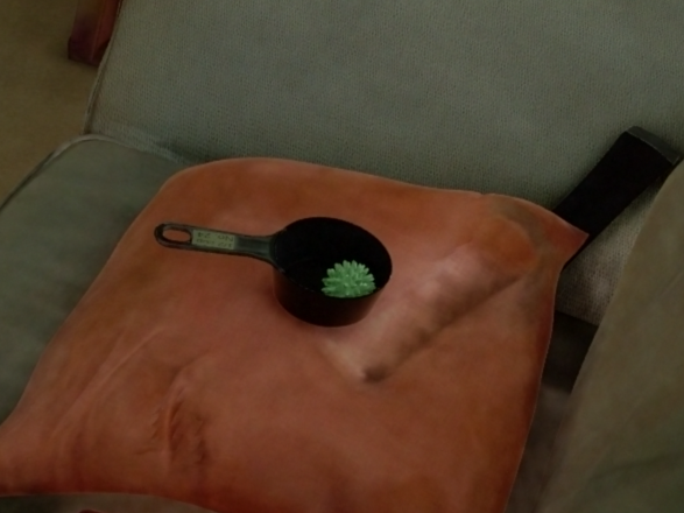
how far the point at column 104, row 90 from the black measuring cup at column 304, row 257
Report lengths in inches. Answer: 17.2 inches.
how far the point at column 42, row 13 from the point at column 34, row 213
Report lengths in inches. Answer: 44.3 inches.
how far the point at column 569, row 487 from the point at column 93, row 503
Report lengths in inches. Answer: 13.9 inches.
how far the point at column 474, row 187 from the point at column 580, row 350
Report lengths in inches. Answer: 7.2 inches.
Estimate the camera's range to the black measuring cup at column 304, row 257. Report lengths in inches. Answer: 36.6 inches.
What distance is the point at column 93, row 503 from the camera at? Report lengths in inches. Answer: 36.6 inches.
What is the distance between the camera and the point at column 569, row 487? Report lengths in inches. Answer: 32.3 inches.
The point at column 34, row 213 is how far from the camera? Report lengths in inches. Answer: 45.2 inches.
